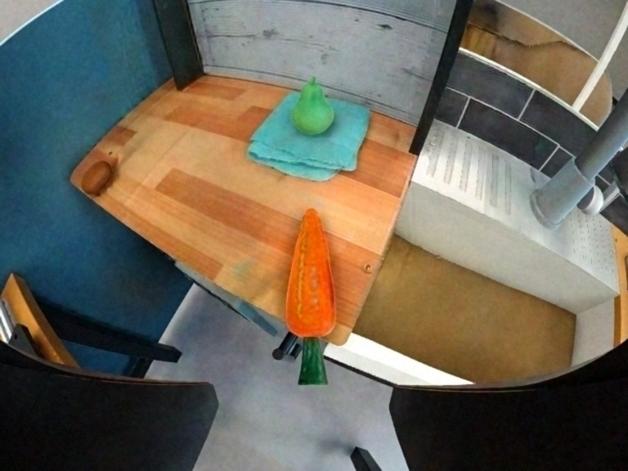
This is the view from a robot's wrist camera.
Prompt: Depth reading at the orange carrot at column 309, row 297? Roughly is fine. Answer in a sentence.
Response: The orange carrot at column 309, row 297 is at a depth of 16 cm.

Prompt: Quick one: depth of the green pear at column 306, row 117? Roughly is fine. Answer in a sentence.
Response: The green pear at column 306, row 117 sits 23 cm from the camera.

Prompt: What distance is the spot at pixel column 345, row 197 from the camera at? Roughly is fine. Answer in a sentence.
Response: Relative to the camera, the spot at pixel column 345, row 197 sits at a depth of 23 cm.

